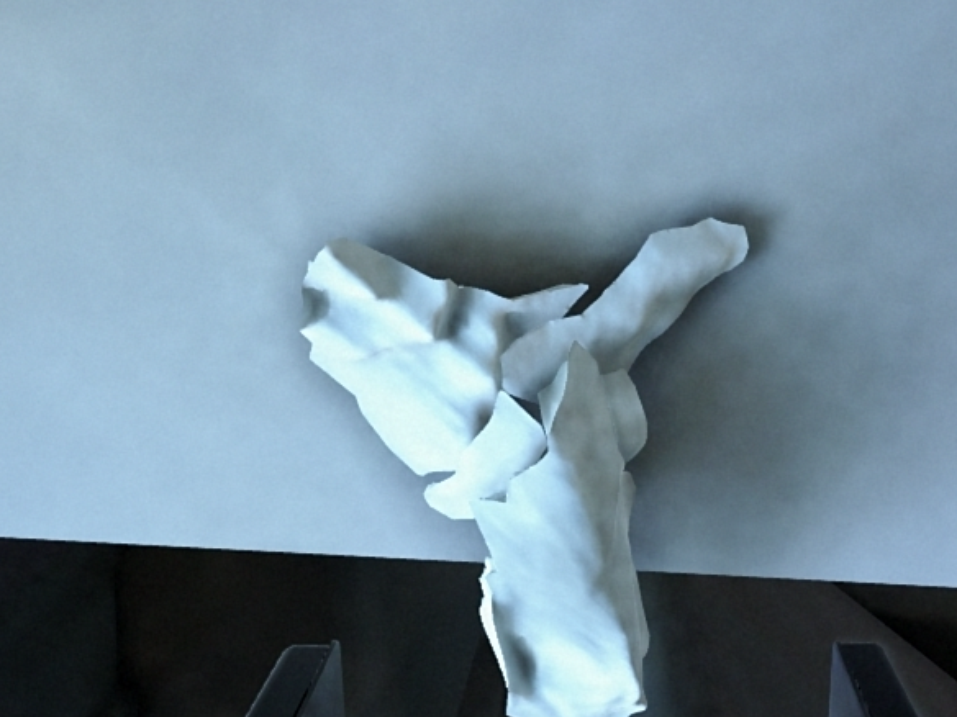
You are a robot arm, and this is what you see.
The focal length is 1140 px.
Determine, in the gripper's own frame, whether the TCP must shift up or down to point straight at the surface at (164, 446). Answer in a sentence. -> In the gripper frame, the vertical direction toward the surface at (164, 446) is up.
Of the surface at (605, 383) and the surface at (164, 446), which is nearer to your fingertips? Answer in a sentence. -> Of the surface at (605, 383) and the surface at (164, 446), the fingers are closer to the surface at (605, 383).
